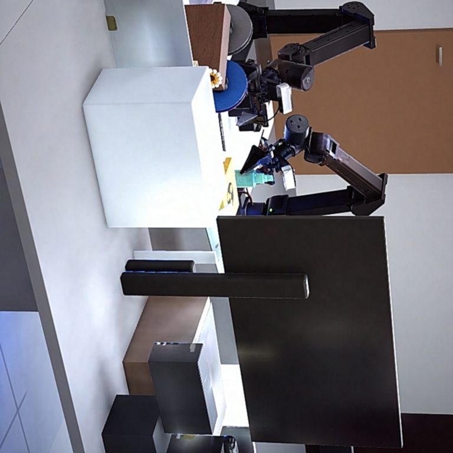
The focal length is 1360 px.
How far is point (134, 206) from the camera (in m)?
2.71
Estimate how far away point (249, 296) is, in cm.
278.6
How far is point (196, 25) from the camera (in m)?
3.10
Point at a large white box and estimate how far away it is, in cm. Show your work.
Pixel: (152, 164)
Edges: (98, 182), (222, 160)
Size in pixels = sqrt((222 - 98)**2 + (182 - 160)**2) = 126 px
Actual size ~ 25.5 cm
Distance from the camera = focal length * actual size / size in pixels = 1360 * 25.5 / 126 = 275.2 cm
